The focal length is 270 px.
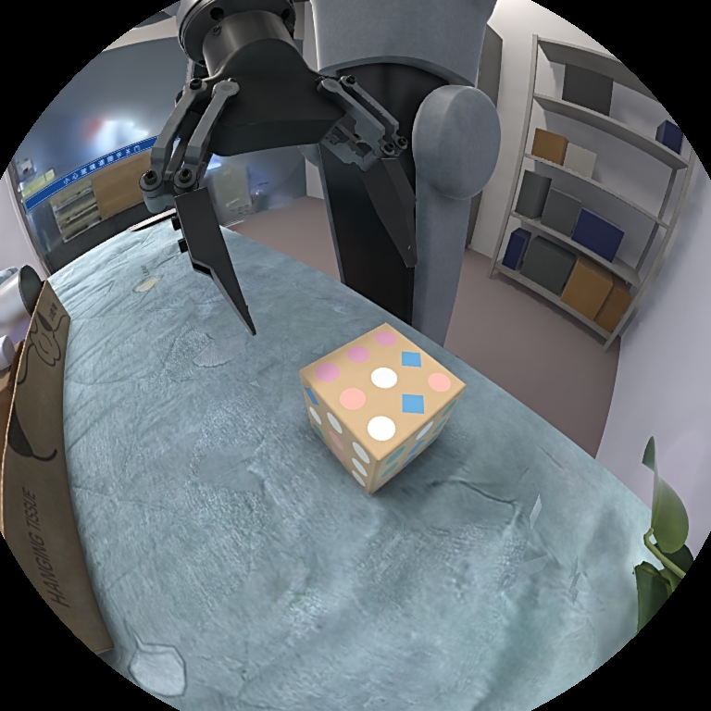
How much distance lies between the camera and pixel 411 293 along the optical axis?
40.8 cm

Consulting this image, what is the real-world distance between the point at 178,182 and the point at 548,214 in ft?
6.259

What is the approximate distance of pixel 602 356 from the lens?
1.264 m

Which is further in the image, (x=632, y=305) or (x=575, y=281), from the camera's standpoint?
(x=575, y=281)

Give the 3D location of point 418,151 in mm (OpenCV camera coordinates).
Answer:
(63, -202, 213)

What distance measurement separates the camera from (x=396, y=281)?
1.288ft

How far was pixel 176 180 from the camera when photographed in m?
0.068

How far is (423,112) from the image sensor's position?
0.600 feet

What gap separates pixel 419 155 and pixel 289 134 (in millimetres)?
180

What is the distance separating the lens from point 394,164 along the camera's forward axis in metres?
0.117

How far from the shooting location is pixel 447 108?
168mm

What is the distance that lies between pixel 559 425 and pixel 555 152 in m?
1.561

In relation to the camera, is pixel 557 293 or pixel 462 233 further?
pixel 557 293

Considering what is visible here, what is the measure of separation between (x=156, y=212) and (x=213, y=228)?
3.6cm

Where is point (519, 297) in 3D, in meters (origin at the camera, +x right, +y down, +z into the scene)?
(1.143, -0.402, 1.634)

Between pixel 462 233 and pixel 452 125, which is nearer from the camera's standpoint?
pixel 452 125

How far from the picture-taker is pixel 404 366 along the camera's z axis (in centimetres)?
12.7
